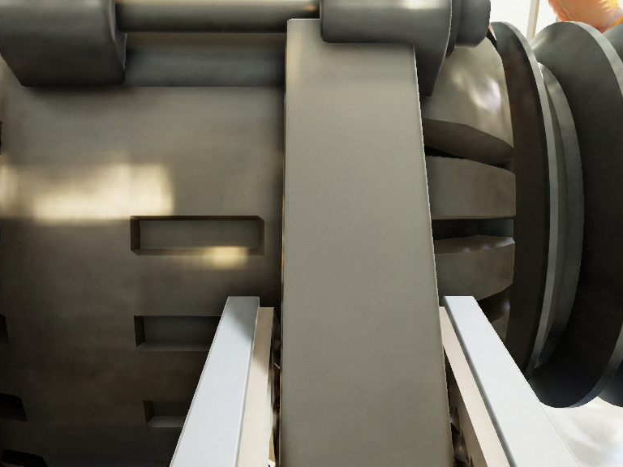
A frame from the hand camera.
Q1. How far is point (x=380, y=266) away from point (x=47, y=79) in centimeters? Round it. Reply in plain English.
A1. Taking depth into account, point (x=380, y=266) and point (x=47, y=79) are 6cm apart.

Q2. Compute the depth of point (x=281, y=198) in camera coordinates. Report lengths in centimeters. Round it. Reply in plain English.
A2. From where the picture was taken, point (x=281, y=198) is about 9cm away.

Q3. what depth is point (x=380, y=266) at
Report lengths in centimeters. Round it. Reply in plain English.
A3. Measured from the camera, point (x=380, y=266) is 7cm away.

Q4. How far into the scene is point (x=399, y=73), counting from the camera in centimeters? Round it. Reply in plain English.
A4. Looking through the camera, point (x=399, y=73) is about 8cm away.

